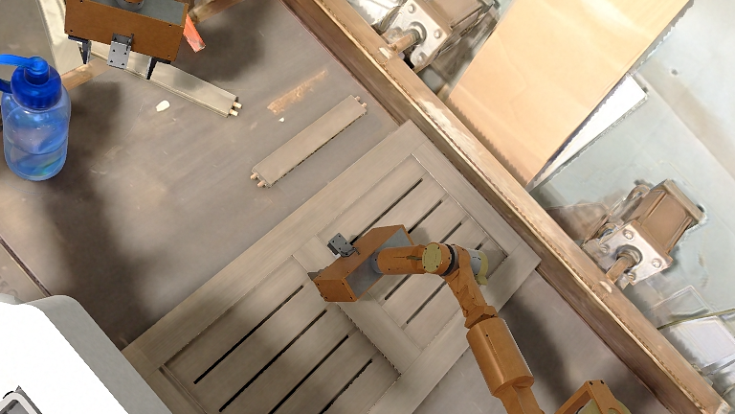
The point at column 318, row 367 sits 1.3 metres from the camera.
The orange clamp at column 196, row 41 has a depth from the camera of 1.5 metres.
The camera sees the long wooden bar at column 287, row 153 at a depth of 1.4 metres.
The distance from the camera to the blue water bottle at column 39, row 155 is 1.2 metres.
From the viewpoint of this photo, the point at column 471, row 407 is 1.4 metres away.
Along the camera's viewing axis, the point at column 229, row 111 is 1.4 metres out.
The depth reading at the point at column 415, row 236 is 1.5 metres.
